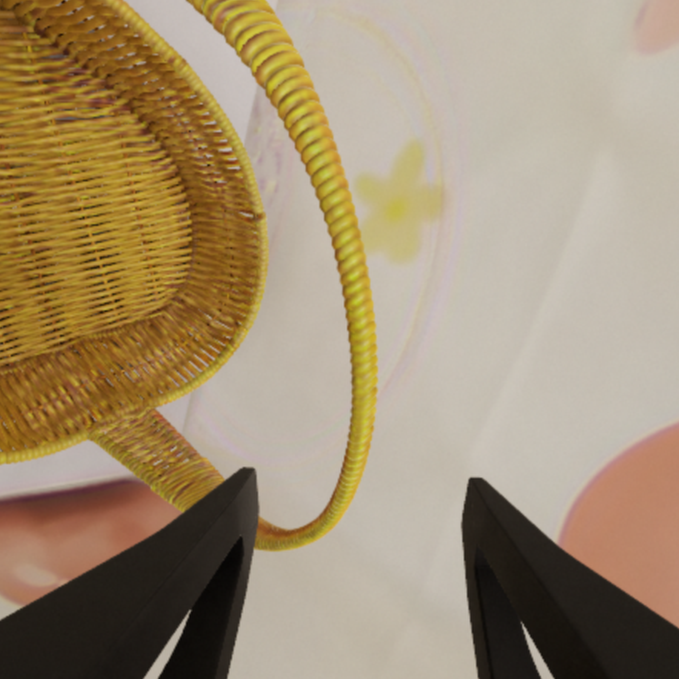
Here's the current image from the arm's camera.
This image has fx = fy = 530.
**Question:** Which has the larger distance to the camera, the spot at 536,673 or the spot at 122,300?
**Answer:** spot at 122,300

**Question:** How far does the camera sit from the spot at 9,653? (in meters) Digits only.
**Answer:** 0.052

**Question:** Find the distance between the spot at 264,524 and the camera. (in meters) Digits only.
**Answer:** 0.245

